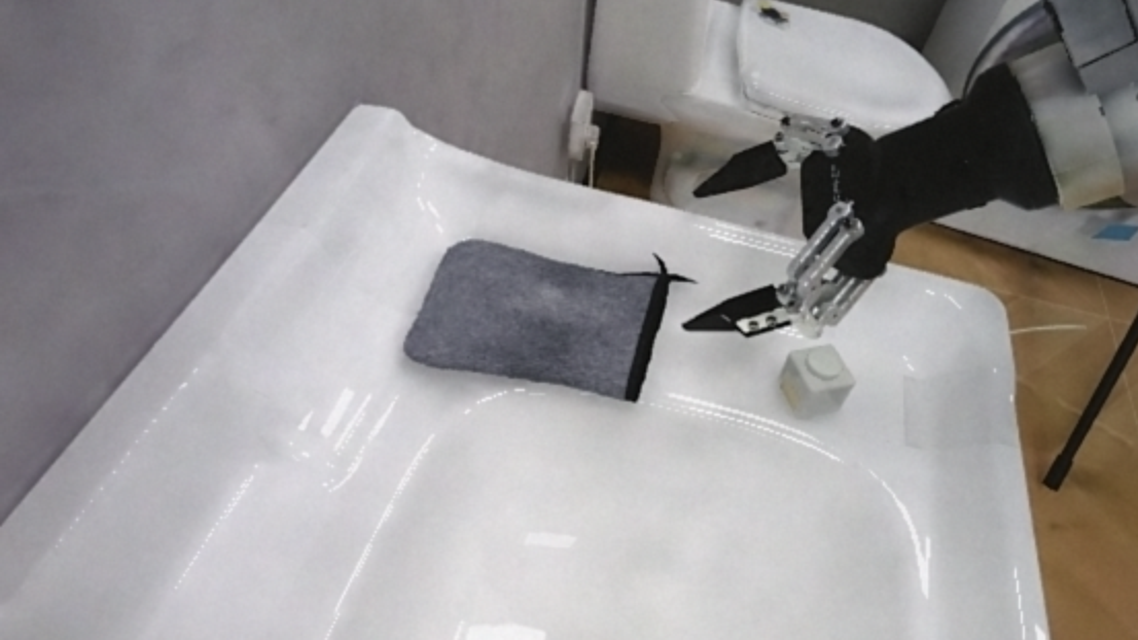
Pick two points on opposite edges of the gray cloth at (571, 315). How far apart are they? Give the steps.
Real size ≈ 14.8 cm
Edge pixels: (428, 291), (658, 330)
Apparent size = √((658 − 428)² + (330 − 291)²) = 233 px
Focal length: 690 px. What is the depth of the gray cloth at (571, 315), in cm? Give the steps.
Distance from the camera = focal length × real size ÷ apparent size = 690 × 14.8 ÷ 233 = 43.8 cm
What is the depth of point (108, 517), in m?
0.30
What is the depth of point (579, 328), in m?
0.43
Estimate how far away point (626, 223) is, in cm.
49.5
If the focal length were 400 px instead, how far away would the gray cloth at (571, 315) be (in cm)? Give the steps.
Distance from the camera = focal length × real size ÷ apparent size = 400 × 14.8 ÷ 233 = 25.4 cm
